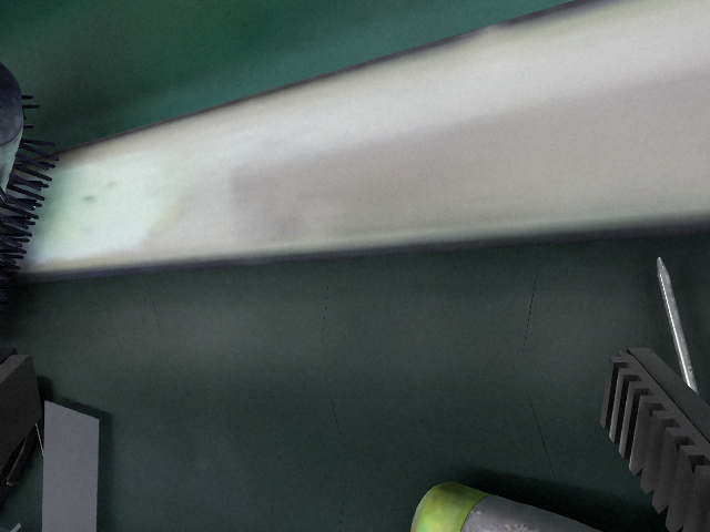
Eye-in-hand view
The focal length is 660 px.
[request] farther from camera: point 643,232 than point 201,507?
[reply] no
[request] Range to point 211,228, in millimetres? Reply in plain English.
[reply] Close to 236 mm.
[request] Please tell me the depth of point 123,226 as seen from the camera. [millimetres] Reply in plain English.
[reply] 266 mm or so.
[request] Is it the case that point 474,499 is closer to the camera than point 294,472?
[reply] yes
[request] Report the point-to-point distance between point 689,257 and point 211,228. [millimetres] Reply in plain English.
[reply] I'd say 153 mm.
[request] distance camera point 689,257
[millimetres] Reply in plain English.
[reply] Looks like 152 mm.
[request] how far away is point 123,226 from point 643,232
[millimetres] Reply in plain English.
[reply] I'd say 196 mm.
